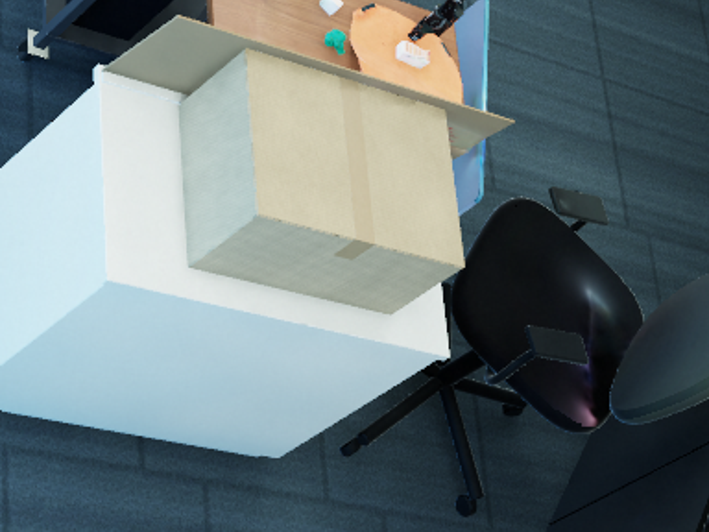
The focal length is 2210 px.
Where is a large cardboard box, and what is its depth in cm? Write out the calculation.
Pixel: (316, 172)
Edge pixels: (181, 149), (457, 214)
Size in pixels = √((457 − 181)² + (214 − 149)²) = 284 px
Physical size ≈ 56.9 cm
Depth = focal length × physical size ÷ size in pixels = 2210 × 56.9 ÷ 284 = 442.8 cm
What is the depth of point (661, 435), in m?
5.39
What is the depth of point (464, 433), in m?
5.37
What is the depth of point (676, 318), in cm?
512.2
